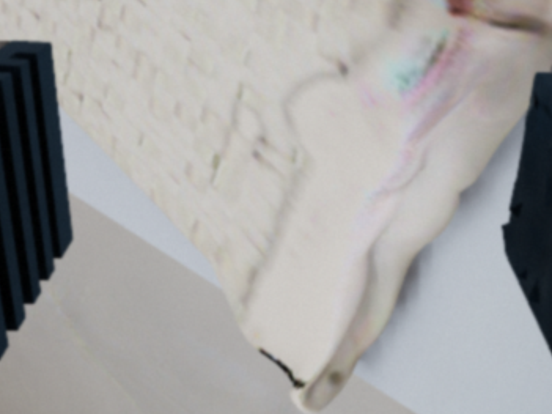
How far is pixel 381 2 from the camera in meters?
0.159

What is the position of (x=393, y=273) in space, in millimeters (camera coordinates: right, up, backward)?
(35, -19, -199)

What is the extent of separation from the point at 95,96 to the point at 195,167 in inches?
2.13

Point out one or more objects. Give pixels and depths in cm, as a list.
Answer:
- cream folded garment (334, 140): 18.3 cm

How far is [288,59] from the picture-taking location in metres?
0.184

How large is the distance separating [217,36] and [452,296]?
112 mm

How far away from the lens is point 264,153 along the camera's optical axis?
0.204 metres

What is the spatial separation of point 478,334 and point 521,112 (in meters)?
0.088

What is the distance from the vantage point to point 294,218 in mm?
199

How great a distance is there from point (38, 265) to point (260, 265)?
0.144 metres

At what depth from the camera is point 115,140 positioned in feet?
0.824

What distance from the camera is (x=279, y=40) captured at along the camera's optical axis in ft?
0.606

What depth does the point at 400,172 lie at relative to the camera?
0.550 ft

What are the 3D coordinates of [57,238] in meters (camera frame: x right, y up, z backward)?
(-0.024, -0.003, -0.076)

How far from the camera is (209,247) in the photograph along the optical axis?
0.235 m
